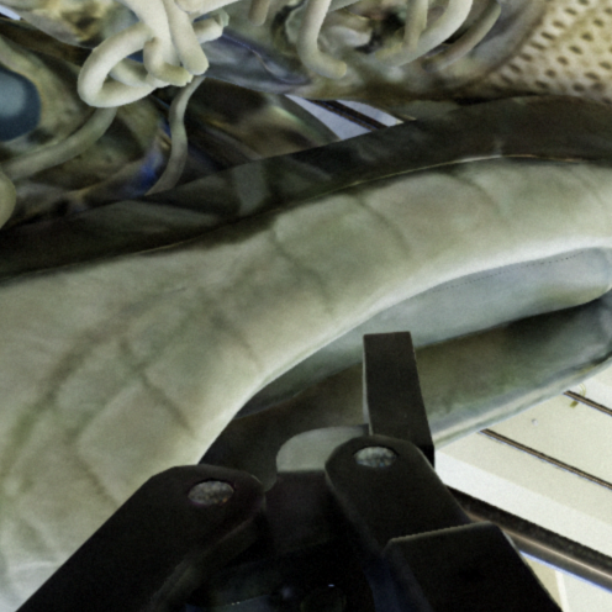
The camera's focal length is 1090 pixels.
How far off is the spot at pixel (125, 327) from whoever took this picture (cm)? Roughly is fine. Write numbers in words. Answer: Twenty-three centimetres.
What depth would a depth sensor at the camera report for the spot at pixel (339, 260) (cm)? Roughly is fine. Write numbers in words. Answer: Twenty-two centimetres.
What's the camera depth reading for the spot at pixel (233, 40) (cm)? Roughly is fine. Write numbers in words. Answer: Twenty-five centimetres.
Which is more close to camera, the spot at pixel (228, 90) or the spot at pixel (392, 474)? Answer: The spot at pixel (392, 474).
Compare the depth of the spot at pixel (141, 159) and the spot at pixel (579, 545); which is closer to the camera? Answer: The spot at pixel (141, 159).
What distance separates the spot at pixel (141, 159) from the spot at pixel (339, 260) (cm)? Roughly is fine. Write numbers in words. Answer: Eight centimetres.
